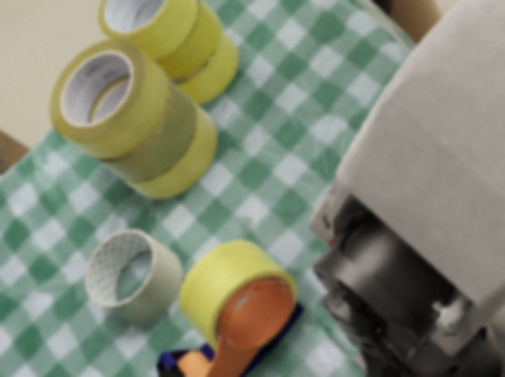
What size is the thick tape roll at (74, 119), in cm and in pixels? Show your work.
Real size ≈ 11.1 cm
Opposite edges: (73, 144), (145, 54)
Size in the image = √((145 - 73)² + (144 - 54)²) = 115 px
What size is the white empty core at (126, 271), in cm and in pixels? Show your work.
Real size ≈ 9.6 cm
Opposite edges: (94, 250), (173, 302)
Size in the image = √((173 - 94)² + (302 - 250)²) = 95 px
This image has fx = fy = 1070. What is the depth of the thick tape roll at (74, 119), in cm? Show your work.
Depth = focal length · real size / size in the image = 1070 · 11.1 / 115 = 103.3 cm
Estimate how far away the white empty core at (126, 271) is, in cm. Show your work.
Depth = focal length · real size / size in the image = 1070 · 9.6 / 95 = 108.1 cm
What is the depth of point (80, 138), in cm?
102.1
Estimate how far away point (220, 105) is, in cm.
113.8
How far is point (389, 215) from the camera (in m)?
0.441
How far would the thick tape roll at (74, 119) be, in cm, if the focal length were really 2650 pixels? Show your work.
Depth = focal length · real size / size in the image = 2650 · 11.1 / 115 = 255.8 cm
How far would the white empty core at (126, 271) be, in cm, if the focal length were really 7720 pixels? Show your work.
Depth = focal length · real size / size in the image = 7720 · 9.6 / 95 = 780.1 cm
